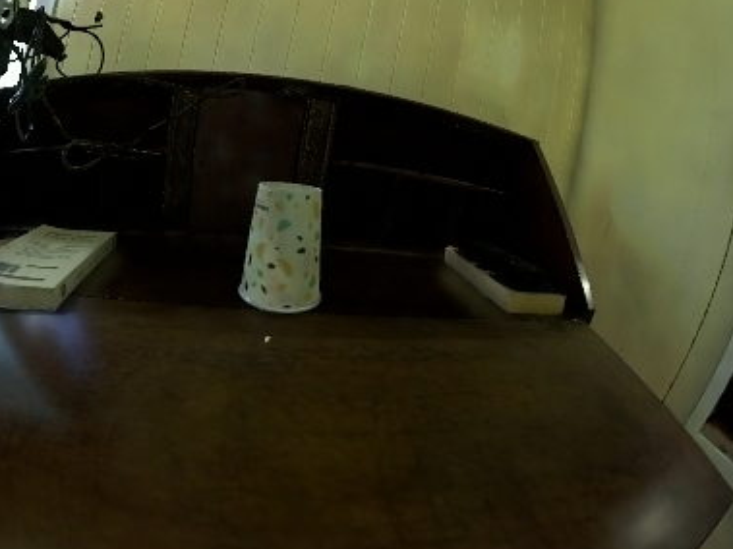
<question>Note to self: check how much farther pixel (196, 39) is from the camera than the thick book seen at (496, 287). I need it in centimeters.</question>
<answer>16.9</answer>
<question>How far into the scene is pixel (318, 122), counting from the camera (centimeters)?</question>
<answer>48.9</answer>
<question>Need depth of the white speckled paper cup seen at (269, 260) from the camera. I need it in centimeters.</question>
<answer>30.3</answer>
<question>Which one is closer to the lens, the cream book seen at (60, 269) or pixel (180, 275), in this image?</question>
<answer>cream book seen at (60, 269)</answer>
